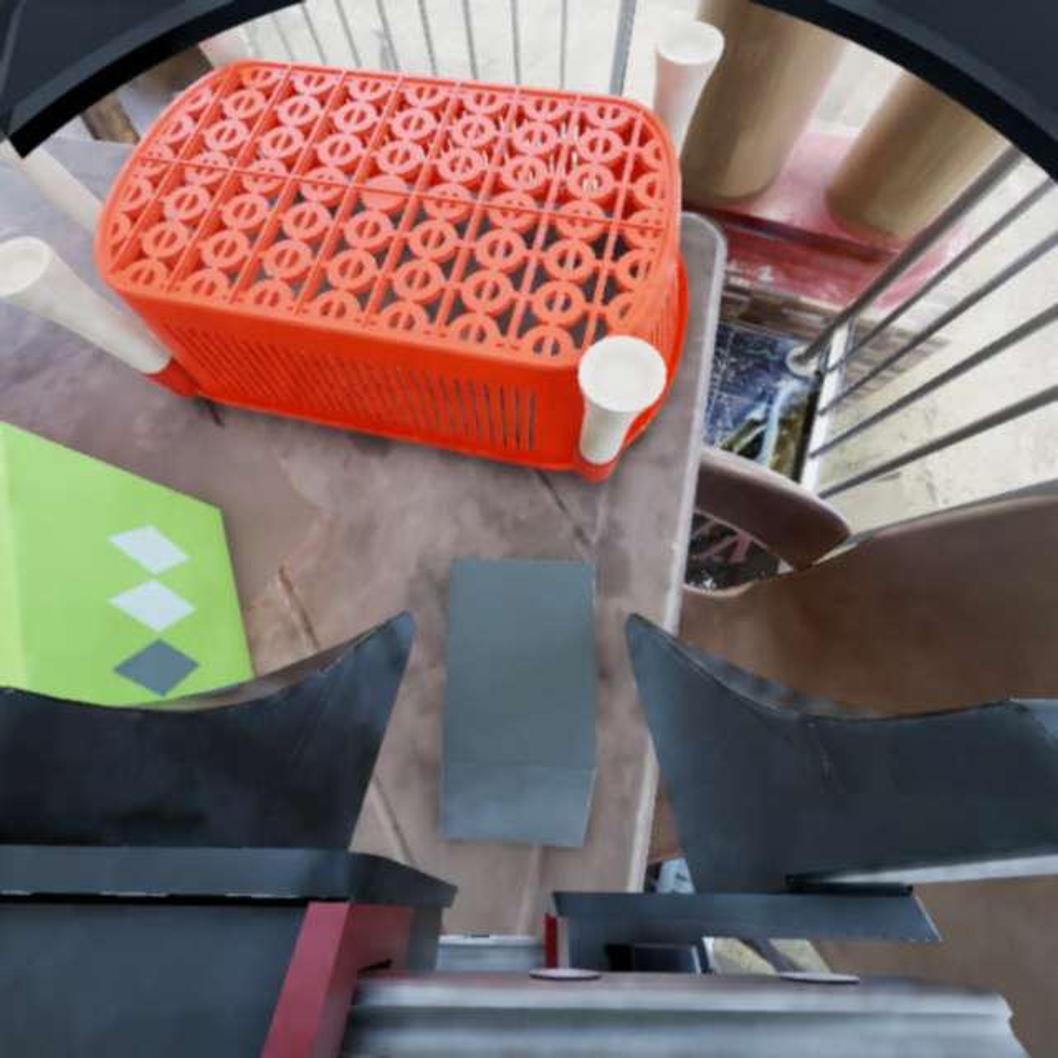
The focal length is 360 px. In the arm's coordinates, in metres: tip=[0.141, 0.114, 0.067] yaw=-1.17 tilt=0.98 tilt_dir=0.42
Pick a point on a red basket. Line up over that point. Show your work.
Red basket: pixel (614, 405)
Going straight down, the gripper lands at: (520, 609)
Gap right in the picture ~ 0.035 m
Gap up in the picture ~ 0.071 m
Picture right, in the arm's axes = (cos(yaw), sin(yaw)) = (cos(-1.17), sin(-1.17)) = (0.390, -0.921)
Picture up, in the arm's axes = (-sin(yaw), cos(yaw)) = (0.921, 0.390)
Move = gap right * picture right + gap up * picture up = 0.035 * (0.390, -0.921) + 0.071 * (0.921, 0.390) = (0.079, -0.005) m
New position = tip + move = (0.141, 0.114) + (0.079, -0.005) = (0.220, 0.109) m
Distance to move = sqrt(0.079**2 + (-0.005)**2) = 0.079 m
Lined up to begin with (within 0.02 m)? 0.079 >= 0.02, so no
